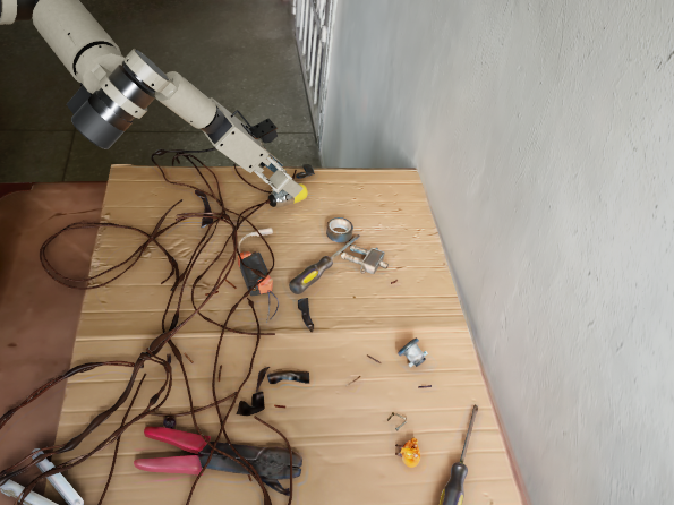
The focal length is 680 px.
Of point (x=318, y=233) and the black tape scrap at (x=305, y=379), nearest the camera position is the black tape scrap at (x=305, y=379).
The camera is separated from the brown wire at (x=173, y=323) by 0.91 m.
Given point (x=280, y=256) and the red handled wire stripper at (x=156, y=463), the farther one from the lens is point (x=280, y=256).
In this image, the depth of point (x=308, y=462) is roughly 0.80 m.
